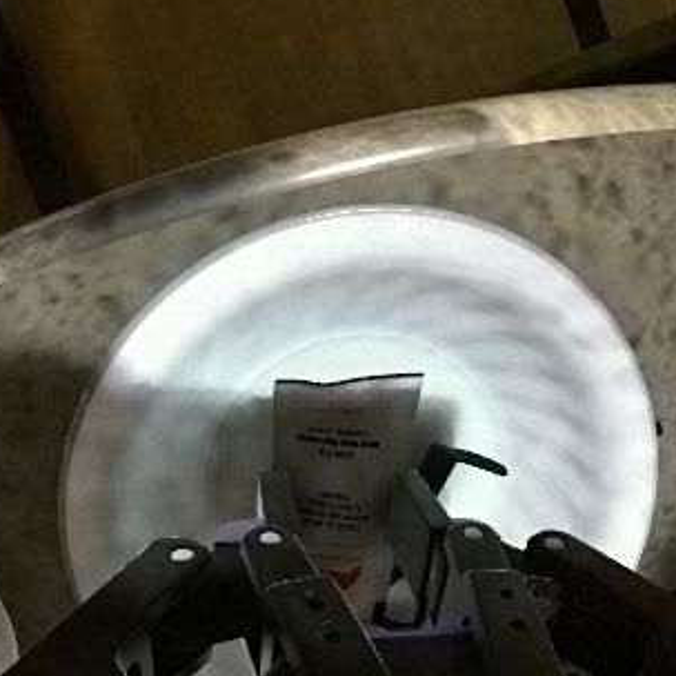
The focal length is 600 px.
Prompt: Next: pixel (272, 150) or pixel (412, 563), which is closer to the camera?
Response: pixel (412, 563)

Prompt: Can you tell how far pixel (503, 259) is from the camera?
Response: 15.1 cm

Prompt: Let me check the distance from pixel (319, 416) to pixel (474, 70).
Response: 104.4 cm

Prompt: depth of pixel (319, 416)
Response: 15.6 cm

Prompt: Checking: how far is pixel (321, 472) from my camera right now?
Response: 16.0 cm

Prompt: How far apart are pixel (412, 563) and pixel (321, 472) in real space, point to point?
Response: 3.5 cm

